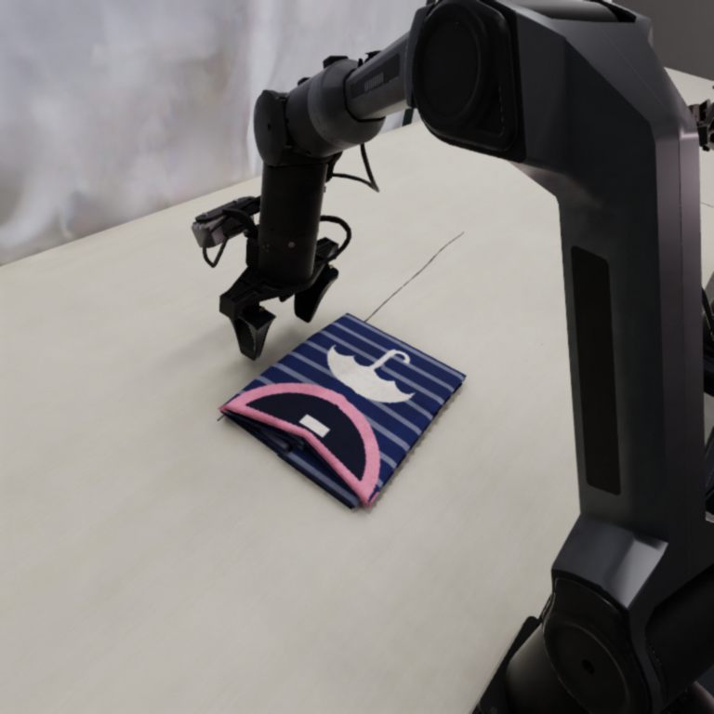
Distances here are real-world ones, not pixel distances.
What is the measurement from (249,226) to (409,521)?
314 millimetres

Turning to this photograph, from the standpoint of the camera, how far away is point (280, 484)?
51.0cm

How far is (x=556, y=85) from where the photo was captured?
0.227 metres

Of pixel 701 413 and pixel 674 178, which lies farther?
pixel 701 413

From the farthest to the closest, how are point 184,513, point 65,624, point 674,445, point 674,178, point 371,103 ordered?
point 184,513 → point 65,624 → point 371,103 → point 674,445 → point 674,178

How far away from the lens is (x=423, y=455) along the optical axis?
560 millimetres

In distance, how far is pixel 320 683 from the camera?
1.285ft

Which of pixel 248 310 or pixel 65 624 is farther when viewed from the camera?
pixel 248 310

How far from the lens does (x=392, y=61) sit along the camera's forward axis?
0.325 m

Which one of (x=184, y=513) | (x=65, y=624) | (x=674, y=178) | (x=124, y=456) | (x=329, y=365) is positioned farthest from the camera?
(x=329, y=365)

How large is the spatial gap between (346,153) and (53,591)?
0.925m

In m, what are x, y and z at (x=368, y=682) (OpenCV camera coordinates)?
(0.008, 0.228, 0.397)

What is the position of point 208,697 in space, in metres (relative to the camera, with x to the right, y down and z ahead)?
(-0.098, 0.226, 0.375)

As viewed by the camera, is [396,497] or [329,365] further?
[329,365]

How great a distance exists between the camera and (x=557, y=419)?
627mm

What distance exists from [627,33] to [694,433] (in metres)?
0.177

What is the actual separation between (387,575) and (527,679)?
5.67 inches

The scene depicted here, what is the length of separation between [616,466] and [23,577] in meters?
0.412

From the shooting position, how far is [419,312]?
74.3cm

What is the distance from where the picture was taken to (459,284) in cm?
80.9

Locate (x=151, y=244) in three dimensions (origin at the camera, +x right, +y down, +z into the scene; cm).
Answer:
(-28.1, -15.4, 77.2)

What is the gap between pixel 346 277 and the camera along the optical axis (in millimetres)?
780

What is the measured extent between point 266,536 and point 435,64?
1.212 feet
